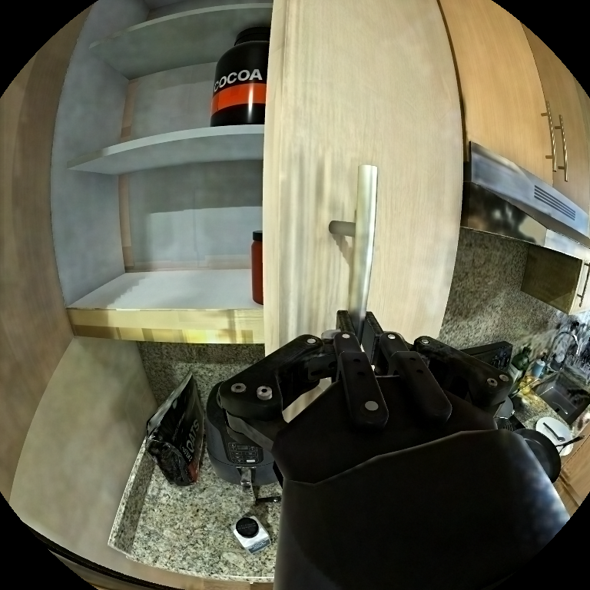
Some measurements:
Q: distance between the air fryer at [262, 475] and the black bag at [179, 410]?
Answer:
My estimate is 311 mm.
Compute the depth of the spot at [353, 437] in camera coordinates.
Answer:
Roughly 64 mm from the viewpoint.
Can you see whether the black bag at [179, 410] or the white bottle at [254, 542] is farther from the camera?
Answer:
That's the black bag.
